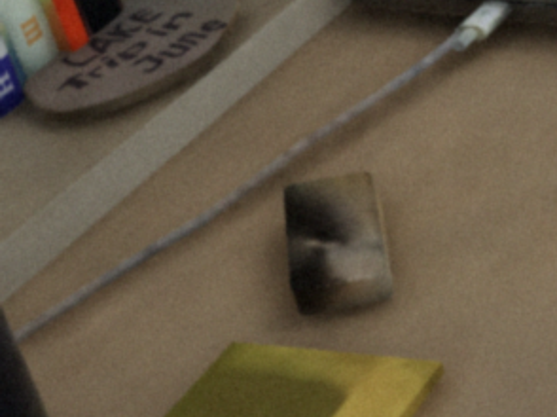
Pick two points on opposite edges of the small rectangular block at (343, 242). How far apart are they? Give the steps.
Physical size ≈ 3.0 cm
Edges: (288, 251), (384, 236)
Size in the image = √((384 − 288)² + (251 − 236)²) = 97 px
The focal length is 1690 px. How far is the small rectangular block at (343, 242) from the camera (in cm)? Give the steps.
Depth = focal length × physical size ÷ size in the image = 1690 × 3.0 ÷ 97 = 52.3 cm
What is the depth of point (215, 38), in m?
0.627
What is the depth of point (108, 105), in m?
0.602
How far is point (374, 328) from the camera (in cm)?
49.1
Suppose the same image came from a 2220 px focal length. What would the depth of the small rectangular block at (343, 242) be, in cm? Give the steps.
Depth = focal length × physical size ÷ size in the image = 2220 × 3.0 ÷ 97 = 68.7 cm
